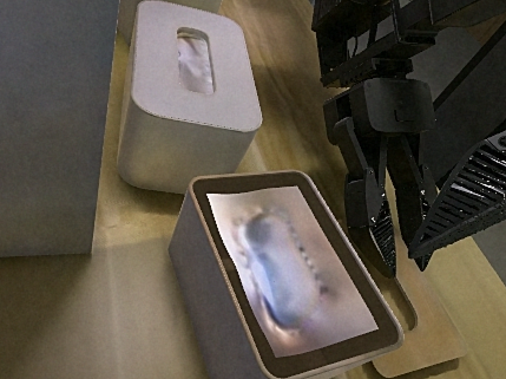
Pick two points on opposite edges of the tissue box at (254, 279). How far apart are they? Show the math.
Real size ≈ 12.5 cm
Endpoints: (185, 303), (352, 247)
Size in pixels = √((352 - 185)² + (303 - 247)²) = 176 px
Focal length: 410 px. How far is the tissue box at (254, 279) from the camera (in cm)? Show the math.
Distance from the camera = focal length · real size / size in pixels = 410 · 12.5 / 176 = 29.1 cm
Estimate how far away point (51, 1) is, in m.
0.160
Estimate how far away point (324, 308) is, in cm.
25.5
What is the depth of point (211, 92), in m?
0.356
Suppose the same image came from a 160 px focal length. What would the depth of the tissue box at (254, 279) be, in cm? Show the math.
Distance from the camera = focal length · real size / size in pixels = 160 · 12.5 / 176 = 11.4 cm
